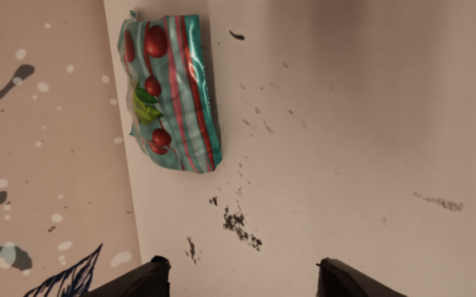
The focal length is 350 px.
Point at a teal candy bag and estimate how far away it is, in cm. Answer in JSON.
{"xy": [145, 56], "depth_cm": 24.5}
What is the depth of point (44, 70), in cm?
39.0
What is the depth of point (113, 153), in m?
0.45
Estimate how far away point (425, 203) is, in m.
0.17
